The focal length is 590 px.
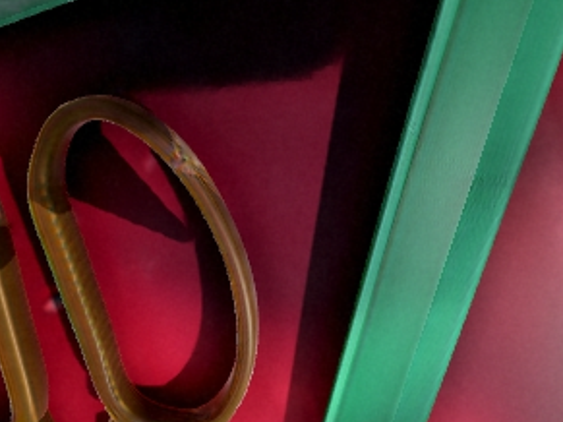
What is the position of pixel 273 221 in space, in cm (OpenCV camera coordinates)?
(-0.2, 0.3, 14.6)

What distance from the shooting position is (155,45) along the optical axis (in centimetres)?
13.7

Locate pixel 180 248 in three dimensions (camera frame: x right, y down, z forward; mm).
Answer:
(-25, 10, 148)

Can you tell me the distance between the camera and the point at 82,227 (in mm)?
148

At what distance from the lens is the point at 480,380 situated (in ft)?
0.508

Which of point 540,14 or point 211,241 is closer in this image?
point 540,14

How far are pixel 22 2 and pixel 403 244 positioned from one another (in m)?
0.099

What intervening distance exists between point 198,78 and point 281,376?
0.261 feet

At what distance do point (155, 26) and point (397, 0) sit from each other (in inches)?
2.14

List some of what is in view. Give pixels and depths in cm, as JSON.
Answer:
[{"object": "long green strip", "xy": [482, 66], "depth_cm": 12.8}]

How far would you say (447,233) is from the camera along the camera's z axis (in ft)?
0.458

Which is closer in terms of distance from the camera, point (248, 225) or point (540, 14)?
point (540, 14)

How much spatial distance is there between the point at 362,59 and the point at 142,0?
5.1 cm

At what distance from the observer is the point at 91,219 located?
0.147m

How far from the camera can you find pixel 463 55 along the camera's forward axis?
127mm

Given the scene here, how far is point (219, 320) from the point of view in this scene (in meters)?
0.153

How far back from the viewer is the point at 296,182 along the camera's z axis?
0.471ft
